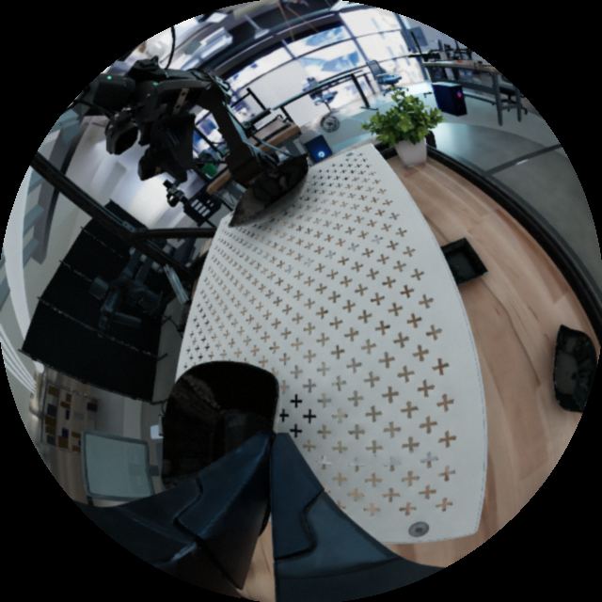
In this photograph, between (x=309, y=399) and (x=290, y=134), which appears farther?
(x=290, y=134)

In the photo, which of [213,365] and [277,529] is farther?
[213,365]

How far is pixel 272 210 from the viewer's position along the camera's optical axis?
0.17 m

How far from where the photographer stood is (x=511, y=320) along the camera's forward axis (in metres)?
0.16

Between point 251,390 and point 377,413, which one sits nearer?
point 251,390

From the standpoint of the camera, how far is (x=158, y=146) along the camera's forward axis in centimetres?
19.1

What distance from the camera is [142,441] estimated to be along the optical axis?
888mm

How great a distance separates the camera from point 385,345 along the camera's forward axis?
0.297ft

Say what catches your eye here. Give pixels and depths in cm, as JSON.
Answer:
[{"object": "green plant", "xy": [413, 142], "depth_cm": 28.4}, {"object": "white perforated shelf stand", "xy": [456, 346], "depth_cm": 7.2}]

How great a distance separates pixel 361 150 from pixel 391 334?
202 mm

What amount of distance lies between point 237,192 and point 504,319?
1623 millimetres

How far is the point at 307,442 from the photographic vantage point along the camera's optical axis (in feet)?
0.28

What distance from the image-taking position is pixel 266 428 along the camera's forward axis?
80 mm

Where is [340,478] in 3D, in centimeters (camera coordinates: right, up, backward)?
(4.6, -21.0, -18.3)

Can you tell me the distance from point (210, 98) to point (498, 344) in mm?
708

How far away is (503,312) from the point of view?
0.543 feet

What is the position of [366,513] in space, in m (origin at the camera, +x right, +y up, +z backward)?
(0.029, -0.094, -0.055)

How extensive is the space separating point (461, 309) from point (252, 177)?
1.471ft
